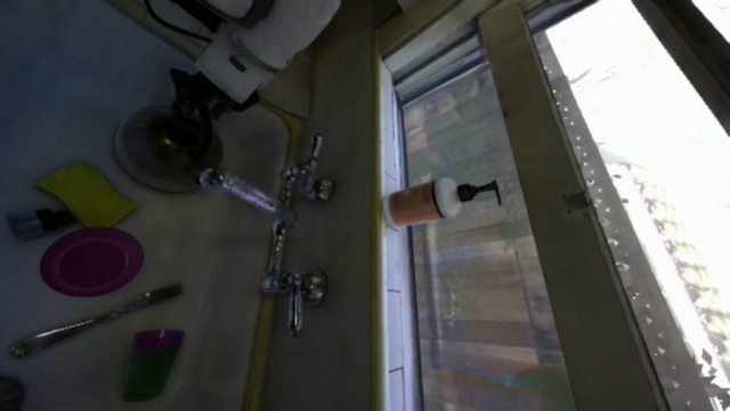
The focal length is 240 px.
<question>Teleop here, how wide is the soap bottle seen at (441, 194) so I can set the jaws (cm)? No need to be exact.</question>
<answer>6 centimeters</answer>
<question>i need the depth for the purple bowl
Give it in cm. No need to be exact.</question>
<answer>45 centimeters</answer>
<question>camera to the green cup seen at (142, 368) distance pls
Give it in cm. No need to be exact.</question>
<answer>41 centimeters</answer>
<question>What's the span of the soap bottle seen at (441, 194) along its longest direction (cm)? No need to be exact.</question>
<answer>12 centimeters</answer>
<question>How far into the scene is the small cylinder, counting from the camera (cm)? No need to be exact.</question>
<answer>37 centimeters</answer>
